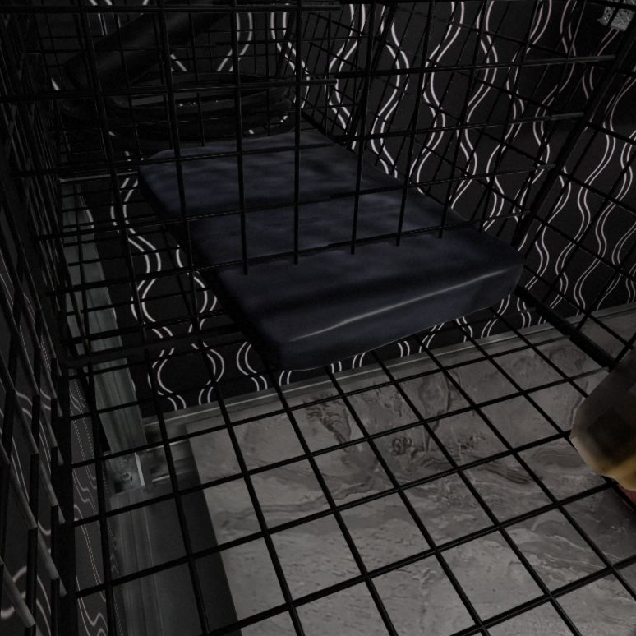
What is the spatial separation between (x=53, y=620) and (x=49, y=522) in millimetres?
164

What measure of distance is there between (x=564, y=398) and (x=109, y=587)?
506 mm

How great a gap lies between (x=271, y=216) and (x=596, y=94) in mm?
89

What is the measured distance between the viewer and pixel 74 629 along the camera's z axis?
0.248 feet

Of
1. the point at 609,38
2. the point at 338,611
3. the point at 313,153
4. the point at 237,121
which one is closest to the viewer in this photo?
the point at 237,121

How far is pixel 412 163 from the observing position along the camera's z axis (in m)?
0.455

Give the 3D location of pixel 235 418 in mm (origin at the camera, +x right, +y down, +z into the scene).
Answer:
(-75, 91, 474)

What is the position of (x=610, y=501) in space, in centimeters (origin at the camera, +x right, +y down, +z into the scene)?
(23.1, 14.5, 41.5)

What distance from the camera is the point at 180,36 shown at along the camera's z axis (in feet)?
0.779

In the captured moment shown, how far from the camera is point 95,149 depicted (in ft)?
0.769

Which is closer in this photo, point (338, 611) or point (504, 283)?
point (504, 283)

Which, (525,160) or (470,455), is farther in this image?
(525,160)

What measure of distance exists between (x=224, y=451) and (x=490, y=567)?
22.4cm

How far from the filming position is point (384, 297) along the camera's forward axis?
0.121 metres

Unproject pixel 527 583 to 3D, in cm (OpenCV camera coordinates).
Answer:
(14.5, 18.3, 36.0)

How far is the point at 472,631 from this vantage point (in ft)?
0.256

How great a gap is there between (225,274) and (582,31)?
18.13 inches

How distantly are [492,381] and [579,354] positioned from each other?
0.375 ft

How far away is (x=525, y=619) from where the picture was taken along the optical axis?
13.40 inches

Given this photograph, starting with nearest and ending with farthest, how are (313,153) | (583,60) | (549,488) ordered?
(583,60) → (313,153) → (549,488)

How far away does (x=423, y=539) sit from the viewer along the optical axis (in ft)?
1.259

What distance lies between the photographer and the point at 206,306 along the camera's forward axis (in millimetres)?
453

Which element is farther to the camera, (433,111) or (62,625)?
(433,111)
